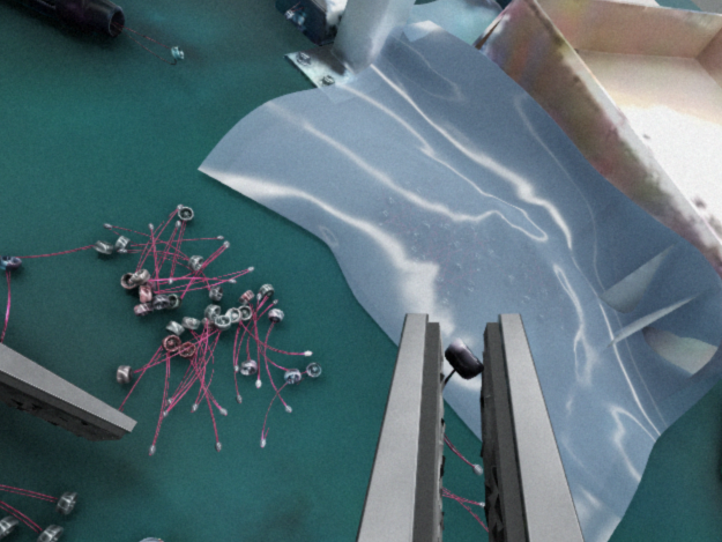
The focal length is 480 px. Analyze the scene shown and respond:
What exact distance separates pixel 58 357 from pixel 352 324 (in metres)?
0.127

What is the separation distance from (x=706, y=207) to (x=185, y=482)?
41.2 cm

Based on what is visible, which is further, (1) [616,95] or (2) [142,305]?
(1) [616,95]

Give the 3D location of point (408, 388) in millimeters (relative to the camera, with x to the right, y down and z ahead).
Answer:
(7, 17, 69)

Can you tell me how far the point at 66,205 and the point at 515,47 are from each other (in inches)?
12.31

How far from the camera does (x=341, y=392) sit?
249 millimetres

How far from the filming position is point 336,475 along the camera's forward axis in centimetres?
22.7

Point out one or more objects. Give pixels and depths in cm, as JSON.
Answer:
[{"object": "small wired component", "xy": [461, 362], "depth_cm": 8.0}]

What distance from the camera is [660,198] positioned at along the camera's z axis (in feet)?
0.883

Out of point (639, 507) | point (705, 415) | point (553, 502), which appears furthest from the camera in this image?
point (705, 415)

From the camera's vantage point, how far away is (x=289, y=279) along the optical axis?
0.901 feet

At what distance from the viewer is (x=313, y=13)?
377mm

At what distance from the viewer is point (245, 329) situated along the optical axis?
0.250 m

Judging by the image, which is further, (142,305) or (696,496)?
(696,496)

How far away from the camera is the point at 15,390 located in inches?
6.22

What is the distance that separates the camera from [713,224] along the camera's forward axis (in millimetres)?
342

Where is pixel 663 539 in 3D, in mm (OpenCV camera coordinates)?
(181, 161, 256)
